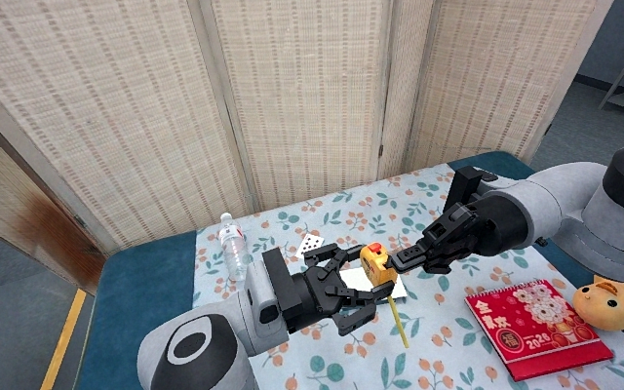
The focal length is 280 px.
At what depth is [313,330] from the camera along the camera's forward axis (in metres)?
0.64

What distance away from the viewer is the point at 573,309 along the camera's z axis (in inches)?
24.50

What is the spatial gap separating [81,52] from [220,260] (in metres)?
0.57

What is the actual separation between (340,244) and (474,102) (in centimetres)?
78.5

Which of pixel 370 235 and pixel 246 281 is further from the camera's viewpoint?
pixel 370 235

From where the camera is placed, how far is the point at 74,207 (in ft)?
2.40

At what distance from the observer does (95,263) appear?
969 millimetres

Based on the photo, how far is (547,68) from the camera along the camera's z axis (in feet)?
2.90

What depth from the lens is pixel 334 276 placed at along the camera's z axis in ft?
1.41

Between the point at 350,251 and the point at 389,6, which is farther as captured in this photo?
the point at 389,6

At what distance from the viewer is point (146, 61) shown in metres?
0.69

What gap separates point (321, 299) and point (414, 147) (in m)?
1.17

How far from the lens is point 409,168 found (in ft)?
4.84

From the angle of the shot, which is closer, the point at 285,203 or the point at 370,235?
the point at 370,235

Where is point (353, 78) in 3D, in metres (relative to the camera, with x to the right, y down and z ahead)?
(0.114, -0.320, 0.781)

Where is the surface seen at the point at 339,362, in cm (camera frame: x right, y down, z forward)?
(5.8, 34.7, 58.8)

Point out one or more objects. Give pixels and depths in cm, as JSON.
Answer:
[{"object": "yellow tape measure", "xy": [373, 257], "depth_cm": 41.9}, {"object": "red desk calendar", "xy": [524, 313], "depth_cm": 62.2}, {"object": "clear plastic water bottle", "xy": [229, 240], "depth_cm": 76.3}]

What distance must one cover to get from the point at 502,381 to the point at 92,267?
1.25 m
